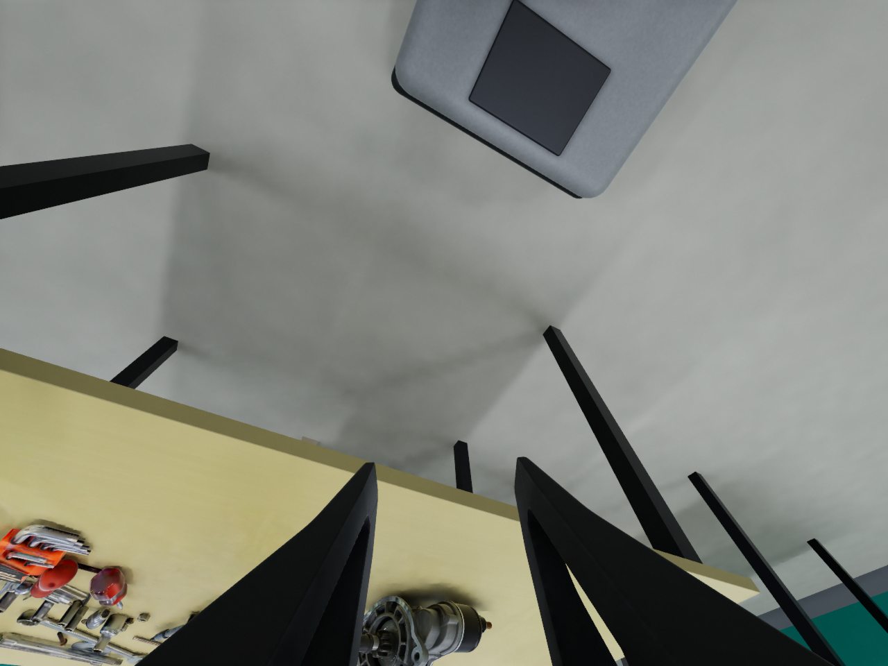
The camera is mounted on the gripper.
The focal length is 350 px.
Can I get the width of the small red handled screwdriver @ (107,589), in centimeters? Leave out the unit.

4.4

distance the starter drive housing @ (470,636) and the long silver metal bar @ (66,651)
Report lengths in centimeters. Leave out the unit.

59.5

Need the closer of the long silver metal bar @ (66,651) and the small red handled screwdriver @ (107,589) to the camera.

small red handled screwdriver

